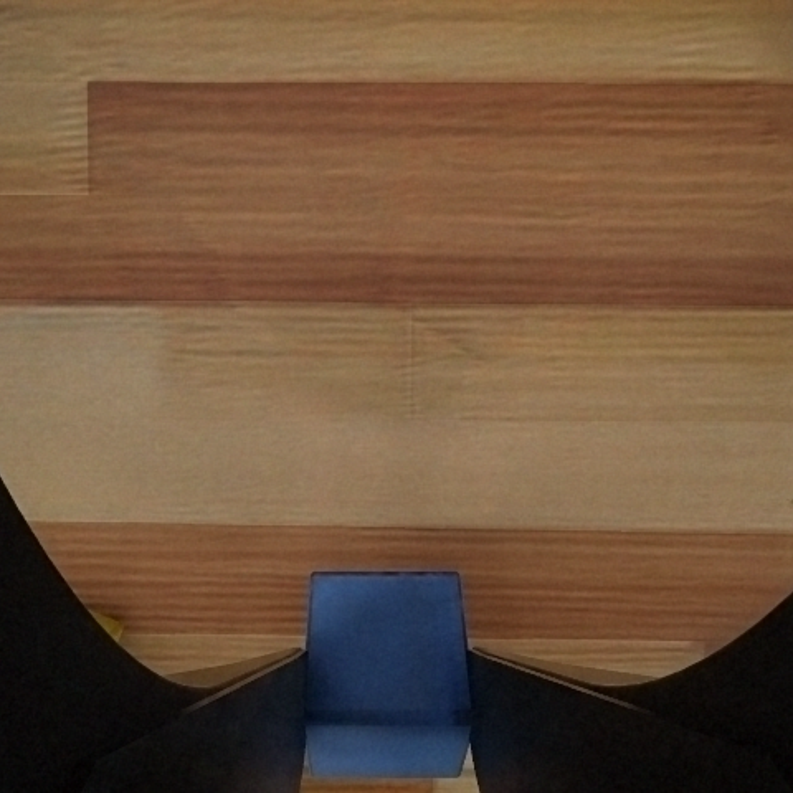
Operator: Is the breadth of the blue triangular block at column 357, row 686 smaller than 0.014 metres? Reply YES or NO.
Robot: NO
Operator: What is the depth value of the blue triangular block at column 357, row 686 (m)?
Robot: 0.113 metres
